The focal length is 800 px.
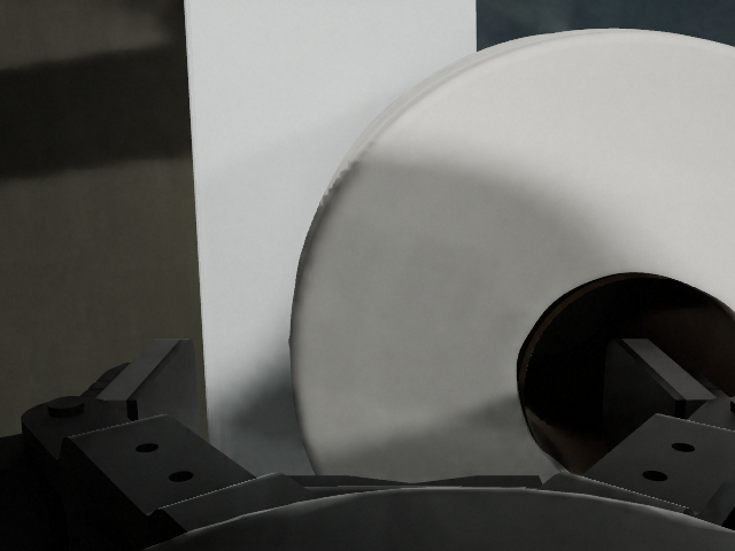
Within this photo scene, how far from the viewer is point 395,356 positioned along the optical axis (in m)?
0.150

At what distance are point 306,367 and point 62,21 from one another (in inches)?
36.30

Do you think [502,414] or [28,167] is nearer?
[502,414]

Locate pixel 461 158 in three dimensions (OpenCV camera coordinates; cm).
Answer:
(1.7, -2.1, 14.2)

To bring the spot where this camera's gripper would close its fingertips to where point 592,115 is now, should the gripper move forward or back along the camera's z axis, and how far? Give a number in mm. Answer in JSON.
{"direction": "back", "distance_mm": 24}

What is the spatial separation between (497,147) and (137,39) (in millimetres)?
895

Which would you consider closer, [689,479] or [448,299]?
[689,479]

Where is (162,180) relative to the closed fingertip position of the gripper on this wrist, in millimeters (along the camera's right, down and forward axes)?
(-255, -136, 817)

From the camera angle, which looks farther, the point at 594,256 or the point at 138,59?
the point at 138,59

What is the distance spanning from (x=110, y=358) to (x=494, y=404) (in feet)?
3.111

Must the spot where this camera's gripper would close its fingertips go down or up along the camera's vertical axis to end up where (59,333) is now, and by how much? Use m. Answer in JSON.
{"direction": "down", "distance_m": 0.052}

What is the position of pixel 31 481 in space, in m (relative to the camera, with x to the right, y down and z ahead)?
(-0.045, 0.028, 0.109)

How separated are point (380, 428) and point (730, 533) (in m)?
0.119

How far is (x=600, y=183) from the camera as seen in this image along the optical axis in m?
0.142

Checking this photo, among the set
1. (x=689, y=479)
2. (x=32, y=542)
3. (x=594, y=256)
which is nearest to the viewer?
(x=689, y=479)

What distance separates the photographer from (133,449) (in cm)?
8.9

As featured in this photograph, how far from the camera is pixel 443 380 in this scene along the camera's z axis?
15.0 cm

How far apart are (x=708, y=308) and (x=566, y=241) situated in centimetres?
4.1

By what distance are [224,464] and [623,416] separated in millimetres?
87

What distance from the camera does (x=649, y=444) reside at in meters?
0.090

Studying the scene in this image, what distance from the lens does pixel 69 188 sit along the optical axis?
98.5cm

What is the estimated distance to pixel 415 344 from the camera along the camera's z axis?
0.149m

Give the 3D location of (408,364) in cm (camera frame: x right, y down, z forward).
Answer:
(0.8, 1.7, 15.0)

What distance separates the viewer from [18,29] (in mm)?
948

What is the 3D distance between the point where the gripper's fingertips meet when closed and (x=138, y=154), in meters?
0.875

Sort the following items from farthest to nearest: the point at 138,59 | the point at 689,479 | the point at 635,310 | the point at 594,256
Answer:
the point at 138,59 > the point at 635,310 > the point at 594,256 > the point at 689,479

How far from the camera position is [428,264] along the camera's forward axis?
0.479 feet
